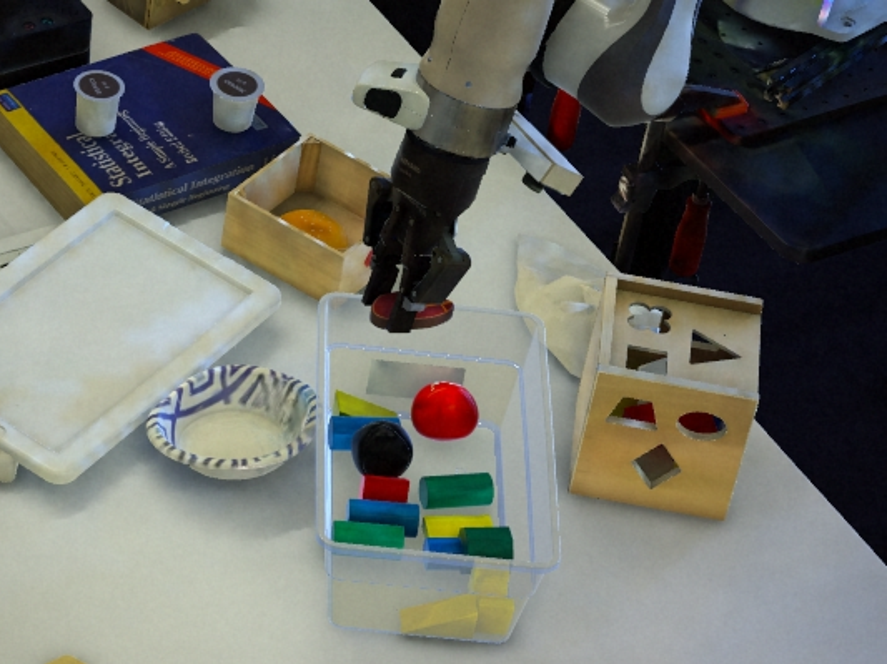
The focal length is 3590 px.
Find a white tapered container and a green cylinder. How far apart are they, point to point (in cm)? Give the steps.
White tapered container: pixel (102, 107), depth ≈ 333.9 cm
Green cylinder: pixel (445, 498), depth ≈ 307.9 cm
Gap in the image plane ≈ 47.0 cm
Depth gap = 333.9 - 307.9 = 26.0 cm
Distance = √(gap in the image plane² + depth gap²) = √(47.0² + 26.0²) = 53.7 cm
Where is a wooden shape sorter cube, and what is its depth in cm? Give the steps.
Position in the image: (719, 380)
Edge pixels: (648, 507), (688, 286)
Apparent span = √((688 - 648)² + (507 - 286)²) = 225 px
True span ≈ 19.8 cm
Distance = focal length × true span / apparent span = 3590 × 19.8 / 225 = 315.9 cm
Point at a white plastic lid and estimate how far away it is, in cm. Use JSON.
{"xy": [79, 305], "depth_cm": 318.6}
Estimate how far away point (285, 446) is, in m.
3.048
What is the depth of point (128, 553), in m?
3.006
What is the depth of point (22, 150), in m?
3.364
